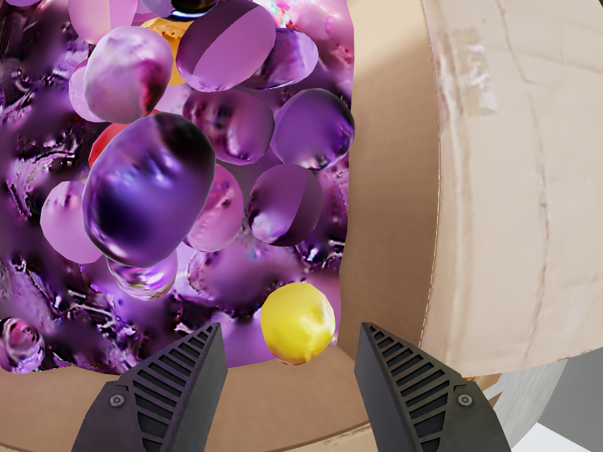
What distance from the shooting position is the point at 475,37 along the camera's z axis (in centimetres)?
8.9

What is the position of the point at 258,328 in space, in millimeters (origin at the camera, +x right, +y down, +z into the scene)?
(-25, 61, 155)

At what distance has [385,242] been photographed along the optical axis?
5.28 inches

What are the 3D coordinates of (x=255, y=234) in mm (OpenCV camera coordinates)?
(-21, 4, 122)

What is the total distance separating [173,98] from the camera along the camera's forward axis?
0.117 metres

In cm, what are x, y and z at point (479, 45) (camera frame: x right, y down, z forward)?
(8.4, -8.4, 9.0)

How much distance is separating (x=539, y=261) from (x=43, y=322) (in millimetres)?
269

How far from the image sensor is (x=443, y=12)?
0.300 ft

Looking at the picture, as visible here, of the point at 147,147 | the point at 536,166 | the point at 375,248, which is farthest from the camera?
the point at 375,248

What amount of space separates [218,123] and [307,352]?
0.365 feet

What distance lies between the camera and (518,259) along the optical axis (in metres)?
0.095

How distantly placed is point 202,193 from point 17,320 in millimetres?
137

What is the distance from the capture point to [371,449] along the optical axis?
0.325 feet

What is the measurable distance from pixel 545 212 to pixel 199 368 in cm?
15.3

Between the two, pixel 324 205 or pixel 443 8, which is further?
pixel 324 205

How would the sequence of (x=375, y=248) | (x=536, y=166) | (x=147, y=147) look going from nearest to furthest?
(x=147, y=147) < (x=536, y=166) < (x=375, y=248)

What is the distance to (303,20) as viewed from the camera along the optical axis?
5.54 inches

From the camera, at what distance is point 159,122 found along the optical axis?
7.1 centimetres

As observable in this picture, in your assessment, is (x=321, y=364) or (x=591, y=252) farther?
(x=321, y=364)

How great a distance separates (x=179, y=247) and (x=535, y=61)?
205mm

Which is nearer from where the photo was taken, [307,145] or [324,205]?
[307,145]

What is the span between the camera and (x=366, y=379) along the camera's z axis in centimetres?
8.9

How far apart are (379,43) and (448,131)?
72 millimetres
